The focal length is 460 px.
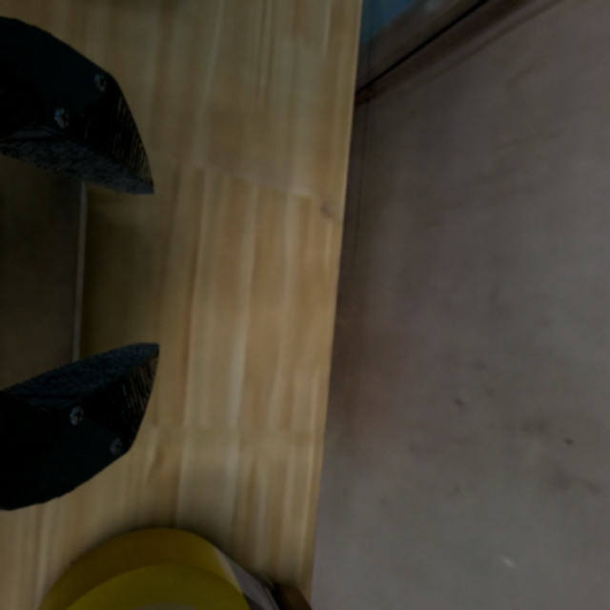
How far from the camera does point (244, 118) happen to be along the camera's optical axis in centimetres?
32.7

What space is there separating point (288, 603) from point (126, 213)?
29.0 centimetres

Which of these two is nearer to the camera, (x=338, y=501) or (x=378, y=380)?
(x=378, y=380)

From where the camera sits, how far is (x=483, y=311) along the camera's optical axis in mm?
422

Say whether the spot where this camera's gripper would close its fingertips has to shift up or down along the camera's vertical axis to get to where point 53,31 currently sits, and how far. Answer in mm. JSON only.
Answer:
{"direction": "up", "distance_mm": 149}

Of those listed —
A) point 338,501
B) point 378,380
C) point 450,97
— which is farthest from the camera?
point 338,501

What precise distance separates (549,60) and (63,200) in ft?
1.26

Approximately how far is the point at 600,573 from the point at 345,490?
34.3cm

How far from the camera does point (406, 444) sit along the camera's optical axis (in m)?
0.51

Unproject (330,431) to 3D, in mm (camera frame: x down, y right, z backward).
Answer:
(182, 36, -665)

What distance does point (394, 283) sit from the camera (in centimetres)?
54.9

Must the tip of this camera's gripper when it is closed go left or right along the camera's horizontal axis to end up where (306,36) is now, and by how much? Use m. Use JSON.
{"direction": "right", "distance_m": 0.067}

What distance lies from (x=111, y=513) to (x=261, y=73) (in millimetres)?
318

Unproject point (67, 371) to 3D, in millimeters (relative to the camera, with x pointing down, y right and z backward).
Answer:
(22, -78, -151)

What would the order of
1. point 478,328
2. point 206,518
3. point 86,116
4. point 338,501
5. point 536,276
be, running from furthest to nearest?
point 338,501 → point 478,328 → point 536,276 → point 206,518 → point 86,116

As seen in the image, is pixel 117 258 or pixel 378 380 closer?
pixel 117 258

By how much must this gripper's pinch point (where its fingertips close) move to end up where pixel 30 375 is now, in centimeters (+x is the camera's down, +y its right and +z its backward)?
(4.5, -5.0, 0.4)

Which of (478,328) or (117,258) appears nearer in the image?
(117,258)

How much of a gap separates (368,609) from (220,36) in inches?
24.10

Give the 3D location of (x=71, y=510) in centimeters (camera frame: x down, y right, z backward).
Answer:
(13.0, -14.7, -29.1)

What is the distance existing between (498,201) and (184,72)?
28.3 cm

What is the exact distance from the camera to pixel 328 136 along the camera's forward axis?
35.4 centimetres

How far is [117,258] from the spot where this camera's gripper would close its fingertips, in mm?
113

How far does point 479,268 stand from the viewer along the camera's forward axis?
1.410 feet

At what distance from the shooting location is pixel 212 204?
320 millimetres

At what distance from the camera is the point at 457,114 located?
47.0cm

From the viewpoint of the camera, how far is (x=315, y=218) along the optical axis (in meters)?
0.35
